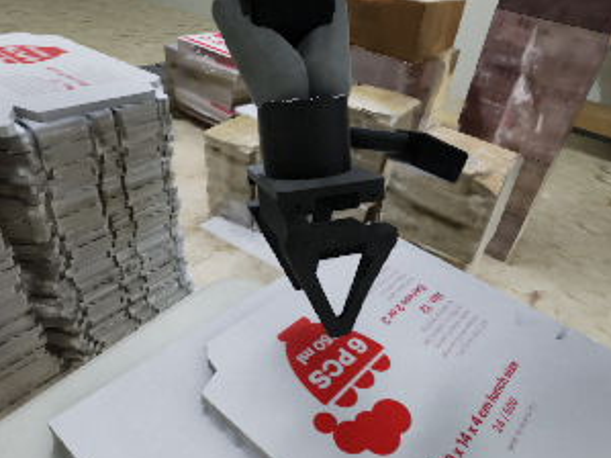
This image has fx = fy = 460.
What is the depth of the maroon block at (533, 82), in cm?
146.9
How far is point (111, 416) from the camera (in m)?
0.30
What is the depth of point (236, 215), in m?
1.71
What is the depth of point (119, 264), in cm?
57.5
